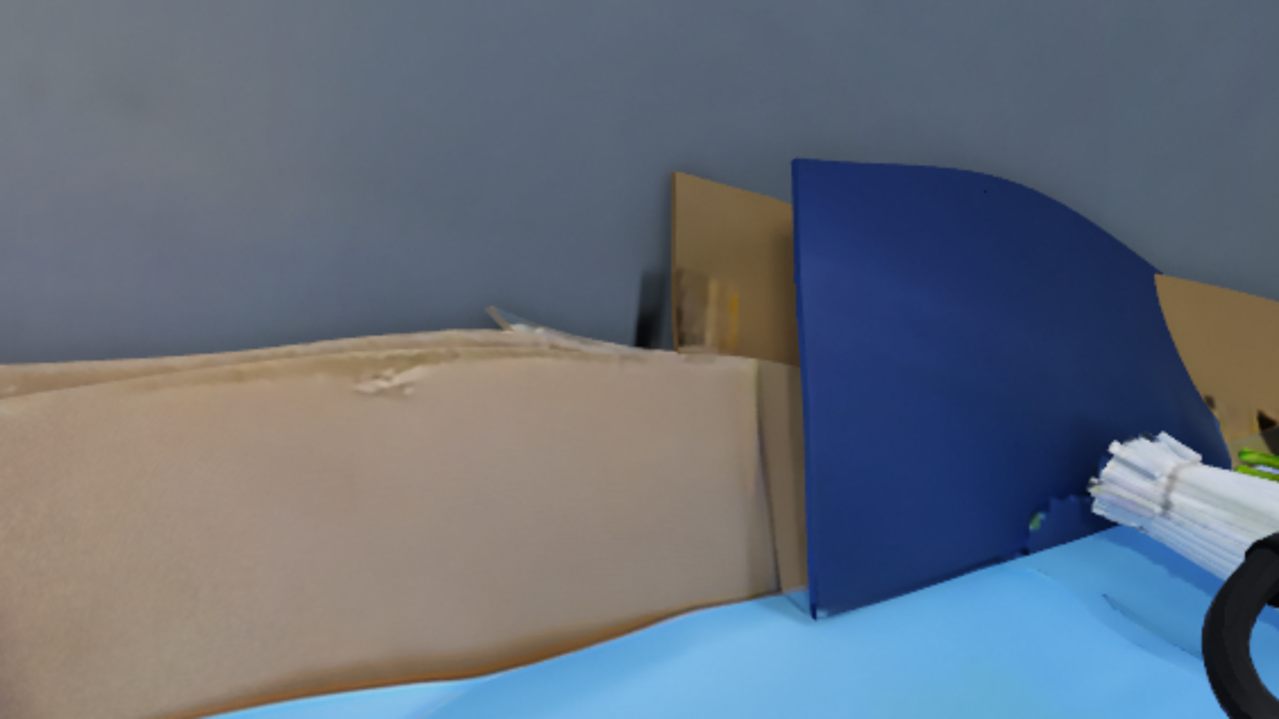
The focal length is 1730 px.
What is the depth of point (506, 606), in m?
0.722
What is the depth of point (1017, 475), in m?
0.839
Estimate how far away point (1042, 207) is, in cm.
89.5
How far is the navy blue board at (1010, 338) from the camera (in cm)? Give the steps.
Physical size ≈ 19.1 cm
Opposite edges: (1003, 179), (1021, 557)
Size in pixels = √((1021 − 1003)² + (557 − 179)²) = 378 px
Distance = focal length × physical size ÷ size in pixels = 1730 × 19.1 ÷ 378 = 87.4 cm
